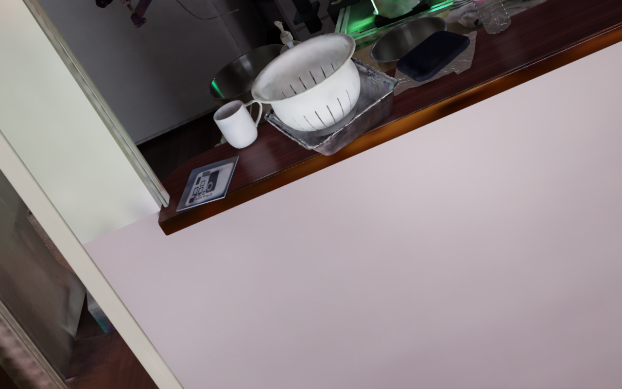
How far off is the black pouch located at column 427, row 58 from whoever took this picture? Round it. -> 11 feet.
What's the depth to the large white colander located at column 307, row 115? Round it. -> Its depth is about 10 feet.
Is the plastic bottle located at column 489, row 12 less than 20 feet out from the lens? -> Yes.
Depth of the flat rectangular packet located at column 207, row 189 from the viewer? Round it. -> Roughly 11 feet from the viewpoint.
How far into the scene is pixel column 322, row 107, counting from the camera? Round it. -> Approximately 10 feet.
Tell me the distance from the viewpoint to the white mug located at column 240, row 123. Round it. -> 11 feet, roughly.
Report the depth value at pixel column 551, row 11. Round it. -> Looks like 10 feet.
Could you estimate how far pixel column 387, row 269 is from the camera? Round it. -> That's 11 feet.
